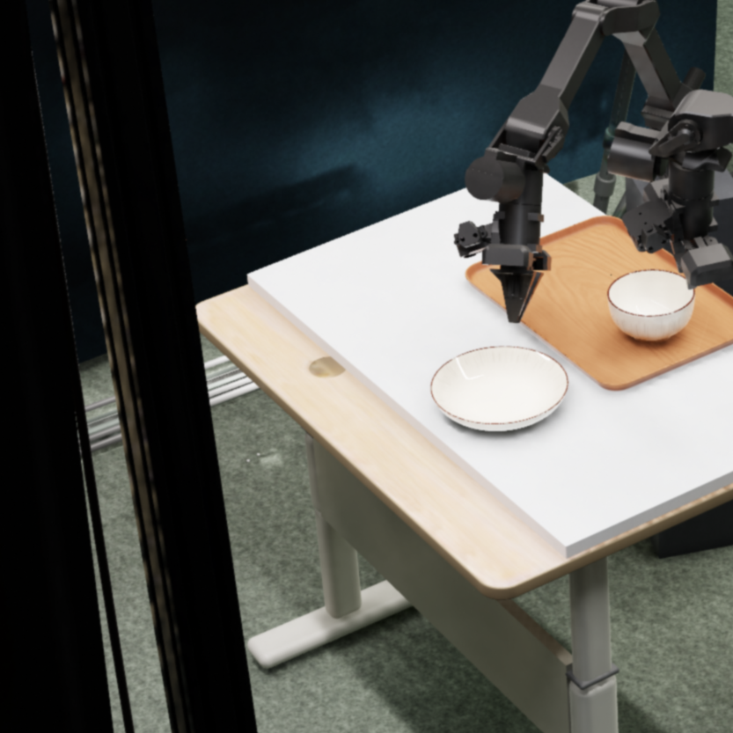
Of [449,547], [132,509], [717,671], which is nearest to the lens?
[449,547]

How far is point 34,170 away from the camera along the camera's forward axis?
181.7 centimetres

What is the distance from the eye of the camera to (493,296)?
12.279 ft

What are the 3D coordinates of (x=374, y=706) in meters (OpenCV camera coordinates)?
(0.012, 0.508, 4.031)

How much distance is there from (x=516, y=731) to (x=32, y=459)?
218.4cm

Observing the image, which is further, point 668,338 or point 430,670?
point 430,670

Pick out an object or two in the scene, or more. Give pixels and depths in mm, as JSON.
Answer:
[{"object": "white plate", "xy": [486, 386], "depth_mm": 3553}, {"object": "white bowl", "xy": [654, 318], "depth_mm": 3552}]

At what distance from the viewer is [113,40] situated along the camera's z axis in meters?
1.941

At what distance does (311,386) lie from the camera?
11.935ft

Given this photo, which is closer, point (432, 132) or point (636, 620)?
point (636, 620)

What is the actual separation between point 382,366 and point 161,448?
1.497 metres

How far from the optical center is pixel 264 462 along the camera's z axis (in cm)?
458.1

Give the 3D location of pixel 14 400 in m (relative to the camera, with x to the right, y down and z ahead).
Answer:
(-0.240, 0.023, 1.836)

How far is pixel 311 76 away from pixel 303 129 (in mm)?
104

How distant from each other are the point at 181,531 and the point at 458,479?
4.188ft

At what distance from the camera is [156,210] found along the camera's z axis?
2.026 metres

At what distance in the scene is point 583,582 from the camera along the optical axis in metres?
3.357

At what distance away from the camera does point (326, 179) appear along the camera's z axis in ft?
16.195
